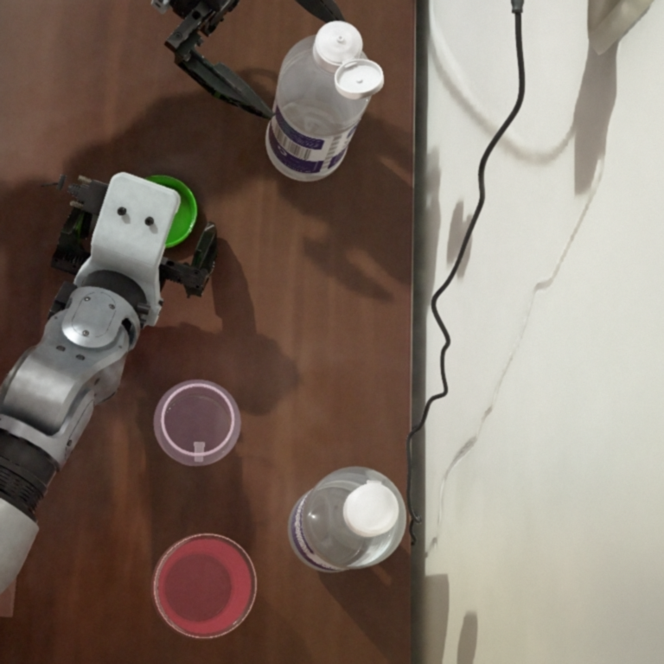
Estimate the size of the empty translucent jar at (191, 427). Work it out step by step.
Real span ~ 6.4 cm
Edge pixels: (166, 453), (228, 391)
Apparent span = sqrt((228 - 166)**2 + (453 - 391)**2) = 88 px
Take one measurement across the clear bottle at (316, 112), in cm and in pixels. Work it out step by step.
Real span ~ 6.5 cm
Edge pixels: (275, 94), (355, 130)
Apparent span = sqrt((355 - 275)**2 + (130 - 94)**2) = 88 px
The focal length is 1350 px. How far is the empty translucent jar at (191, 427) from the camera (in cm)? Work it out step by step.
Distance = focal length * real span / apparent span = 1350 * 6.4 / 88 = 98.2 cm
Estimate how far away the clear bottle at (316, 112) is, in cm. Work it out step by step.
Distance = focal length * real span / apparent span = 1350 * 6.5 / 88 = 99.7 cm
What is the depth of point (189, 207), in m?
1.068
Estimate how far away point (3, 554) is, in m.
0.816
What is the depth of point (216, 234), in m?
1.036
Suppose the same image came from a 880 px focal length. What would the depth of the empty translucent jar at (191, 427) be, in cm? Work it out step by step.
Distance = focal length * real span / apparent span = 880 * 6.4 / 88 = 64.0 cm
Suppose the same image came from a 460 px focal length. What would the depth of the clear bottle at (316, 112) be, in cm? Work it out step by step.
Distance = focal length * real span / apparent span = 460 * 6.5 / 88 = 34.0 cm
